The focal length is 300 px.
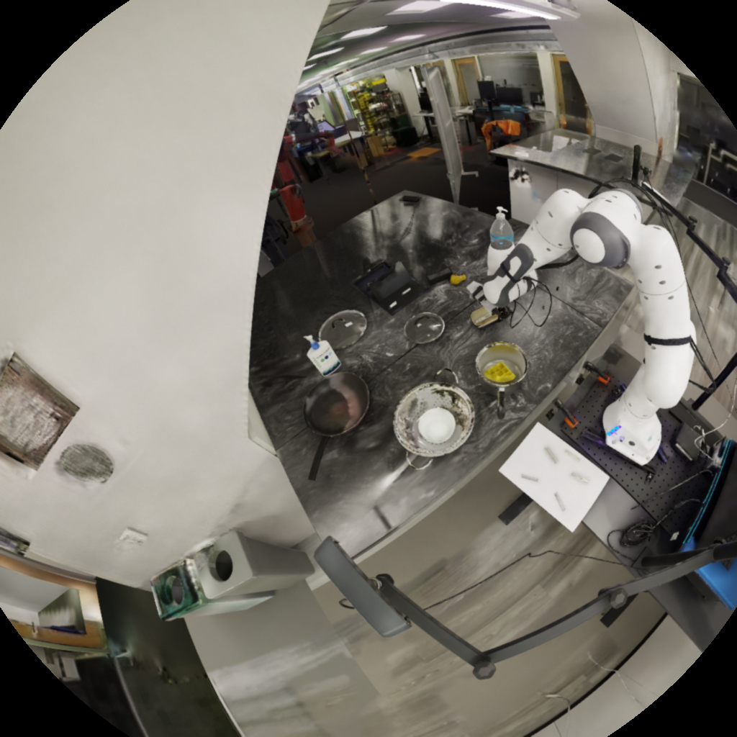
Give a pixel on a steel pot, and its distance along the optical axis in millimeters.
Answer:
(516, 354), 949 millimeters

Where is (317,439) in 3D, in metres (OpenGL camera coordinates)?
(-0.191, -0.263, -1.089)

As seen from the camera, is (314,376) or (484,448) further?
(314,376)

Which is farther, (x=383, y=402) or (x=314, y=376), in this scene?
(x=314, y=376)

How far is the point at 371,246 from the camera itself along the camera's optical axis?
173.5 centimetres

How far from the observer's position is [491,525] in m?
1.57

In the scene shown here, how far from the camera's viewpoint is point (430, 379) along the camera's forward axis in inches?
42.59

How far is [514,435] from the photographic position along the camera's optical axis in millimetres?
1854

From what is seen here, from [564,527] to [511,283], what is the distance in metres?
1.61

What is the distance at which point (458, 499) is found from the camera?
1.74 metres

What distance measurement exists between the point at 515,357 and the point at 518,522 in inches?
47.24

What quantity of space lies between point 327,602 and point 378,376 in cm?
158.8

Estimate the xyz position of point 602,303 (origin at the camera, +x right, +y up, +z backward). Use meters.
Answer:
(0.995, 0.277, -1.001)

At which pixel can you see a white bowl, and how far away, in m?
[430,422], 0.964 m

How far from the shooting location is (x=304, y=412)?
112.4 cm

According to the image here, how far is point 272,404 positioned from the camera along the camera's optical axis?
4.126ft

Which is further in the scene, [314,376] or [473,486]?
[473,486]

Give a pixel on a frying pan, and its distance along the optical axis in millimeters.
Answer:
(343,406), 1132 millimeters

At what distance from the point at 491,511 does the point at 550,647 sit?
101.4cm

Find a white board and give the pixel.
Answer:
(584, 497)

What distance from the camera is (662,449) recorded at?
23.13 inches

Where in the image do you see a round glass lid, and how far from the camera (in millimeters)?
[355, 327], 1326 millimeters
